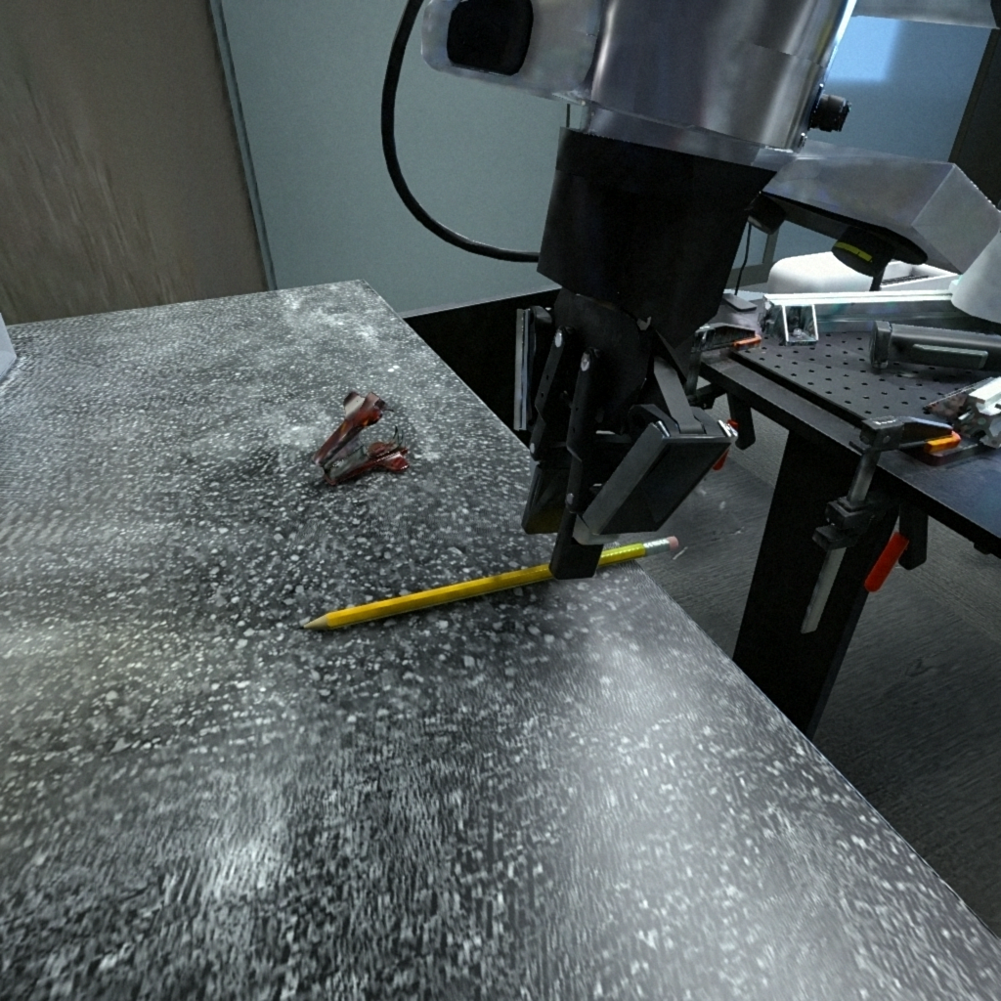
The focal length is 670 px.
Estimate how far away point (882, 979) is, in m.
0.190
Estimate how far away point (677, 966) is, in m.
0.193
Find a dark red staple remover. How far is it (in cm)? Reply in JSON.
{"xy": [342, 449], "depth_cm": 40.0}
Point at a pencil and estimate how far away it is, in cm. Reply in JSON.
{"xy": [409, 604], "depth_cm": 31.0}
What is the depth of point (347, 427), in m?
0.397
